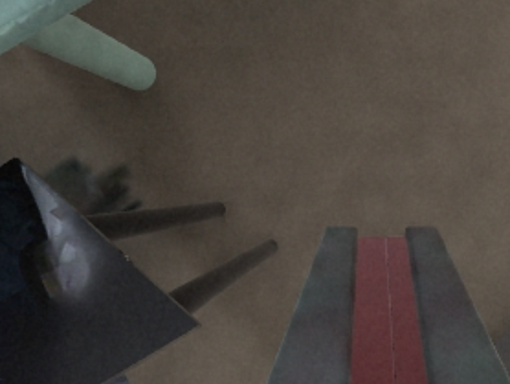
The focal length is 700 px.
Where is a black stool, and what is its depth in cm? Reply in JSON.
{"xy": [15, 298], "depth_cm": 42.7}
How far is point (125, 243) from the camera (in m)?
1.079
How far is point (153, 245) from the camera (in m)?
1.078
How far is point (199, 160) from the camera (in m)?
1.064
